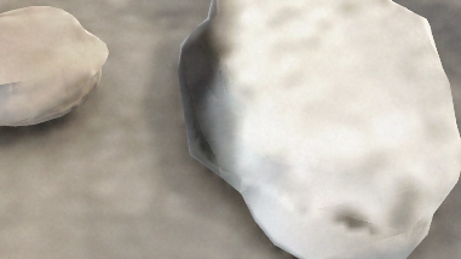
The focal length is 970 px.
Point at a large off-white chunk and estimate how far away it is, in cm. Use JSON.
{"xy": [369, 174], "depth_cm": 35.3}
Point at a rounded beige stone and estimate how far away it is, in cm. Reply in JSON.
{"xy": [62, 64], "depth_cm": 39.2}
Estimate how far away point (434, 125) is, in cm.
36.7
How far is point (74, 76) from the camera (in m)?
0.395
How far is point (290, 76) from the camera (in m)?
0.382
